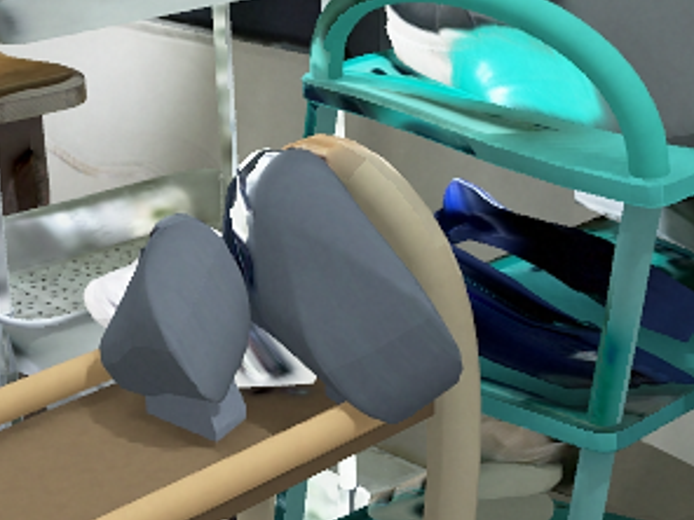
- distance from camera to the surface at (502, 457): 1.54 meters.
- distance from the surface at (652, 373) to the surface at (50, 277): 0.77 meters.
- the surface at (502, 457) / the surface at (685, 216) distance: 0.23 meters.
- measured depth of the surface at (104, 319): 1.27 meters.
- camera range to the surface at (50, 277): 1.87 meters.
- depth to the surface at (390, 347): 1.15 meters.
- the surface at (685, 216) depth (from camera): 1.50 meters.
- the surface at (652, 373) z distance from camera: 1.27 meters.
